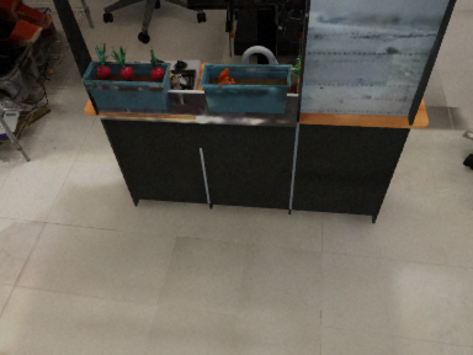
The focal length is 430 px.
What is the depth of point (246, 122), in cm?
140.6
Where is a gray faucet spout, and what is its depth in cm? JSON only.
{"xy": [251, 51], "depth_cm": 126.6}
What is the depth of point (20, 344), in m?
1.573
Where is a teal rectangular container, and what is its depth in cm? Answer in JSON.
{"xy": [253, 95], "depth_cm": 126.8}
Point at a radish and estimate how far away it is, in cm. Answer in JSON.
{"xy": [129, 74], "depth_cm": 132.3}
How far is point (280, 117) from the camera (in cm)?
136.8
